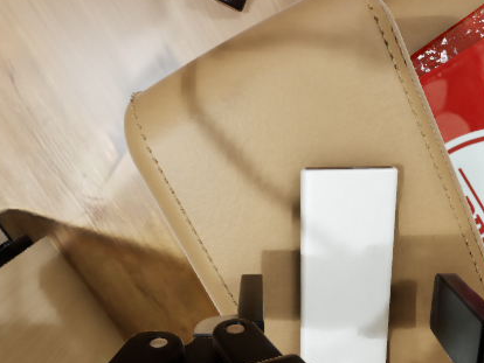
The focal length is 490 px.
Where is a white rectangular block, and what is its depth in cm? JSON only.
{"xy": [354, 204], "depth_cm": 16.4}
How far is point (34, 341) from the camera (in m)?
0.728
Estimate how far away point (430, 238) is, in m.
0.178
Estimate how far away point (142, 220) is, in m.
0.884
